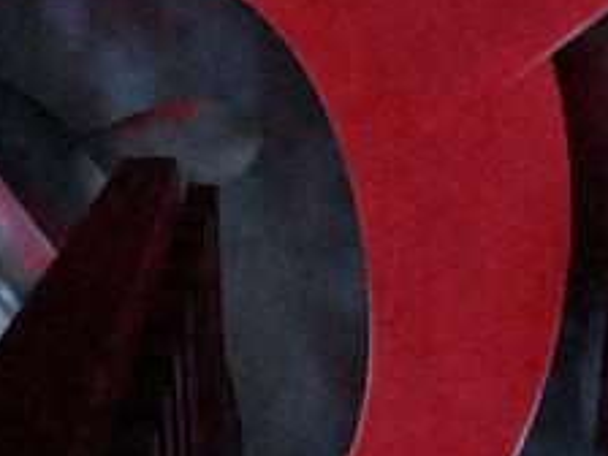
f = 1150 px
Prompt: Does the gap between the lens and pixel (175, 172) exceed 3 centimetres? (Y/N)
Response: Y

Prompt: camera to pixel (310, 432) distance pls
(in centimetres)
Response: Approximately 11.2 centimetres.

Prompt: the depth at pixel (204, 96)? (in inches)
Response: 4.1 inches from the camera.

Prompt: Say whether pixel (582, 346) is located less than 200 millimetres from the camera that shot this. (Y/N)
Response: Y

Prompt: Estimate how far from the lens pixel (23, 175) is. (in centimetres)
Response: About 10.4 centimetres.

